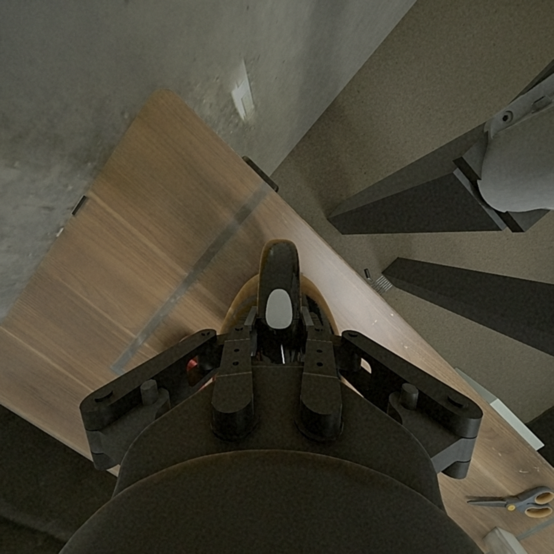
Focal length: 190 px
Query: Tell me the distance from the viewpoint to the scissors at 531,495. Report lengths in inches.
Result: 17.4 inches
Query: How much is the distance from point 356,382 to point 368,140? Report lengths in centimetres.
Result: 136.3 centimetres
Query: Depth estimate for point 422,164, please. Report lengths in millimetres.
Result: 462 millimetres
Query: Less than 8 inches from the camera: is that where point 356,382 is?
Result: Yes
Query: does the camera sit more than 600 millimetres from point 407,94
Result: Yes
